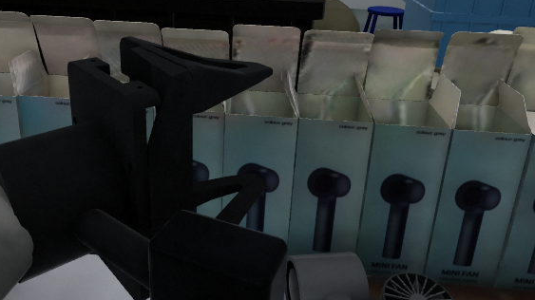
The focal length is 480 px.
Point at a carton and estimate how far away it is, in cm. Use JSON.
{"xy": [460, 219], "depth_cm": 46.5}
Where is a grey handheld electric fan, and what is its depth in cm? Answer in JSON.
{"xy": [318, 289], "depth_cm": 40.1}
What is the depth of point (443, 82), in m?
0.476
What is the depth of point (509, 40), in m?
0.454
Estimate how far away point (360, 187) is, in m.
0.467
